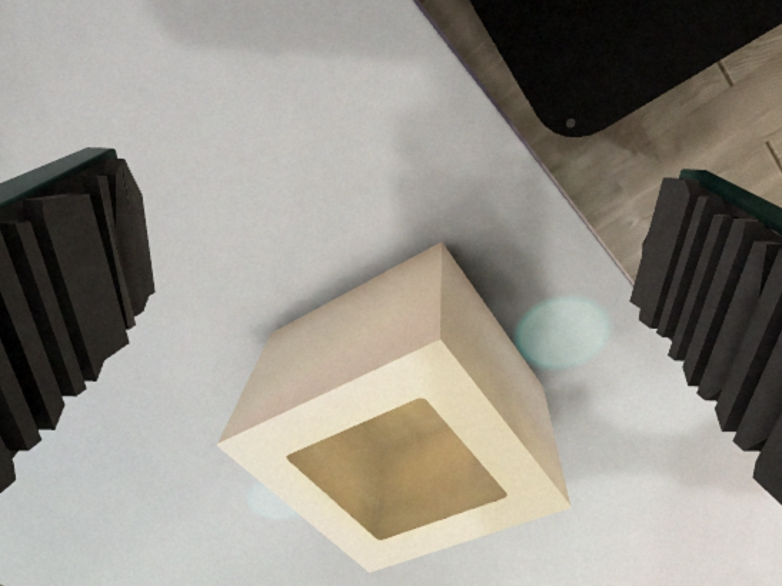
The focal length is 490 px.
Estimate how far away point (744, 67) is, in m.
0.978
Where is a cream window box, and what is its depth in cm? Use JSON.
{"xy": [403, 425], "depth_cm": 21.8}
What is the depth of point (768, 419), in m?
0.054
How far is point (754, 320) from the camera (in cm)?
5.6
